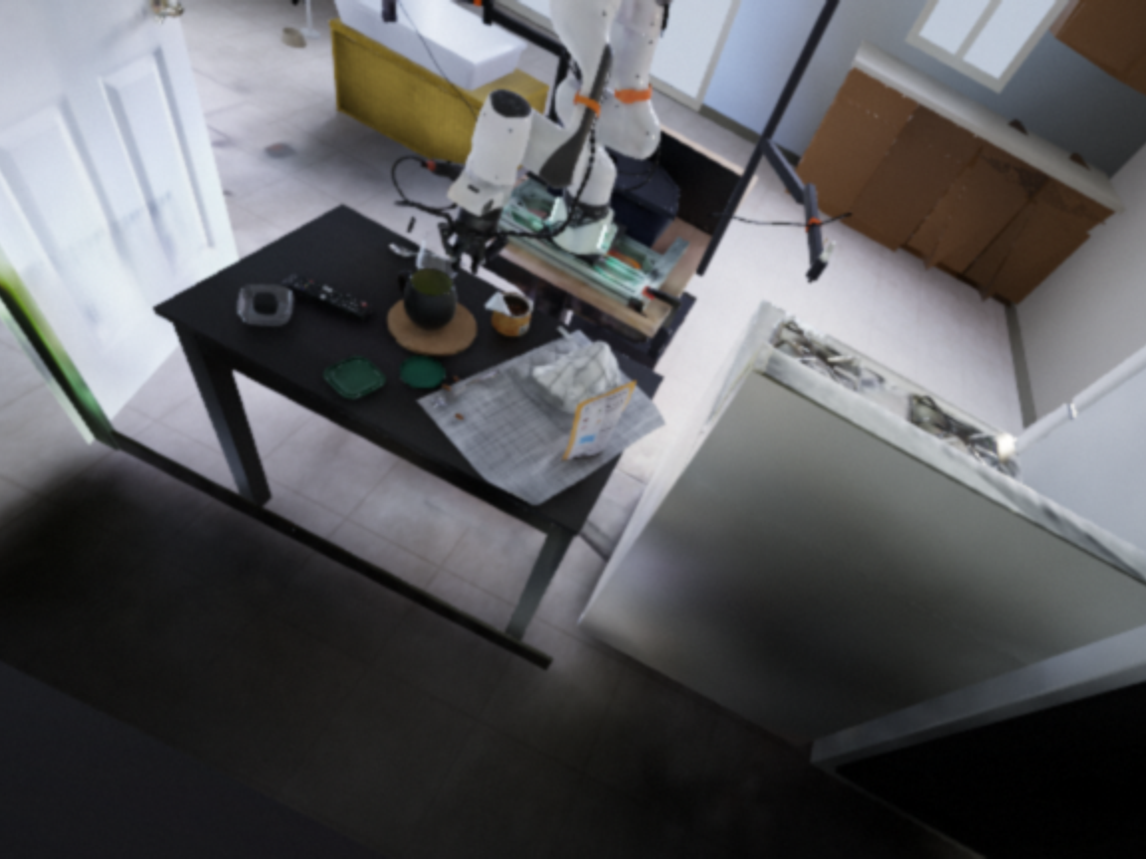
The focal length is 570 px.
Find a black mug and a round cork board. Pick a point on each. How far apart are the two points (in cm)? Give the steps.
Black mug: at (436, 299), depth ≈ 116.4 cm
Round cork board: at (404, 333), depth ≈ 121.4 cm
Gap across the image ≈ 10.6 cm
Depth gap = 121.4 − 116.4 = 5.0 cm
Distance = √(gap across the image² + depth gap²) = √(10.6² + 5.0²) = 11.7 cm
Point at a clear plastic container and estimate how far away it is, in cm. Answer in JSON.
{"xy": [283, 293], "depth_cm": 115.7}
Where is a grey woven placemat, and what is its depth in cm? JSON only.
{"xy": [528, 452], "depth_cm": 114.8}
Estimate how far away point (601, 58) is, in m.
1.000
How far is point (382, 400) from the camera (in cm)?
110.9
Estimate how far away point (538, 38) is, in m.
1.457
